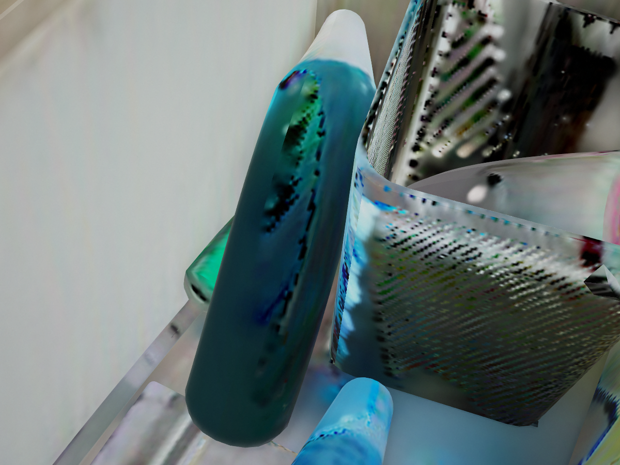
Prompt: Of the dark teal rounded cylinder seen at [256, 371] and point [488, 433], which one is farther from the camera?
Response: point [488, 433]

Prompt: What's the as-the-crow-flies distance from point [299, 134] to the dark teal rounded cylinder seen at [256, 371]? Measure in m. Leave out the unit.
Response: 0.068

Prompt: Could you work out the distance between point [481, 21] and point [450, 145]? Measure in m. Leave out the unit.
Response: 0.053

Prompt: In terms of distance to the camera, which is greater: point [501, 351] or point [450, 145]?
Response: point [450, 145]

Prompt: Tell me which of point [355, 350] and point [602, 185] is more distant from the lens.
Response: point [355, 350]

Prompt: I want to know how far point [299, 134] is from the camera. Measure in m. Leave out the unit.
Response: 0.194

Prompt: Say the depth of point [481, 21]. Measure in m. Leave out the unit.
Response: 0.193

